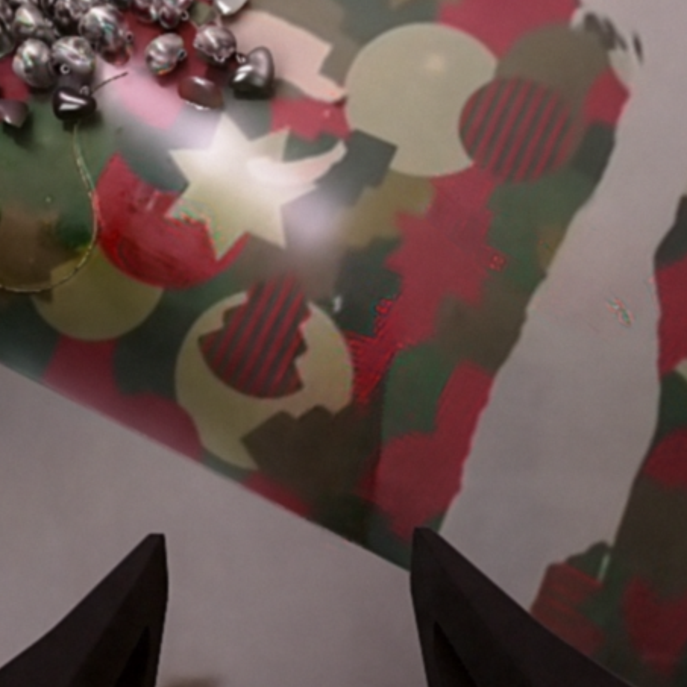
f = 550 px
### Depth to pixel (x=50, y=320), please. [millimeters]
About 173 mm from the camera.

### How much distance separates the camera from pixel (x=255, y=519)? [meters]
The depth is 0.180 m.

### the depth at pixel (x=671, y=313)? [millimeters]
About 199 mm.

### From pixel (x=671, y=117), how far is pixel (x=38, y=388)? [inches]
It comes to 9.3 in.

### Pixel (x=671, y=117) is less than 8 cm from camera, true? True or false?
False

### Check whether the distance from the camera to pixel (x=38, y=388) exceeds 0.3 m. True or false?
False

